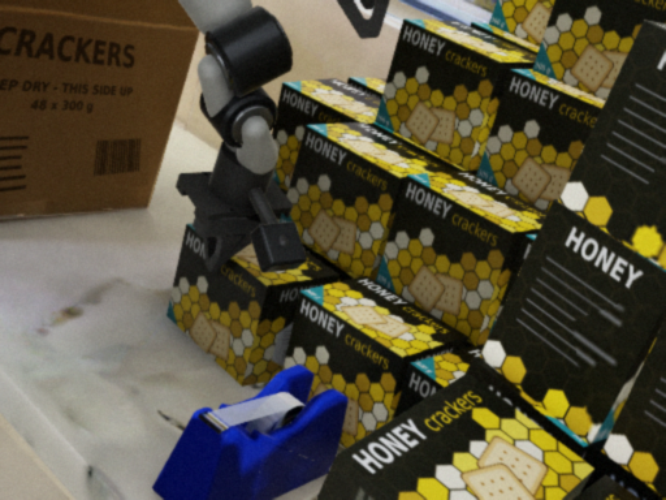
(1) What's the distance from my viewpoint to the point at (x=325, y=155)?
[A] 6.3 feet
[B] 10.3 feet
[C] 16.9 feet
[D] 3.9 feet
Solution: D
(2) how far away is the blue tape dispenser at (x=226, y=439) from the camera in this shot
[A] 1.4 feet
[B] 2.9 feet
Solution: B
(3) Is the point at (x=14, y=130) nearer than 3 feet to the camera or not?
[A] No
[B] Yes
Solution: A
(4) what's the gap in depth from the point at (x=220, y=151) to the point at (x=27, y=132)
[A] 1.8 feet
[B] 0.7 feet
[C] 1.1 feet
Solution: B
